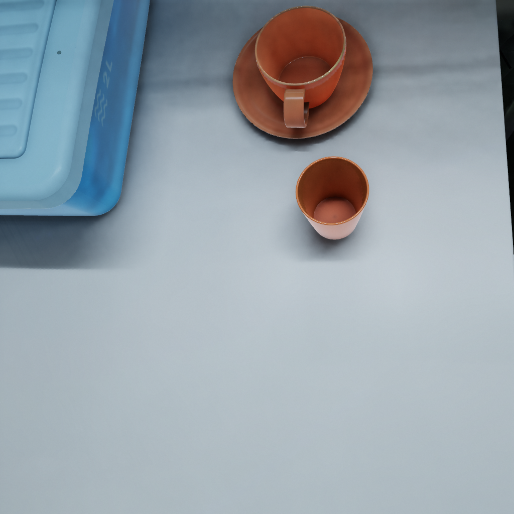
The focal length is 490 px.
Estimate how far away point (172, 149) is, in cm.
36.3
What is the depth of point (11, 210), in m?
0.343
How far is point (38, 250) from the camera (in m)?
0.366
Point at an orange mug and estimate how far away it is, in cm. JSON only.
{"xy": [295, 68], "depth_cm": 35.2}
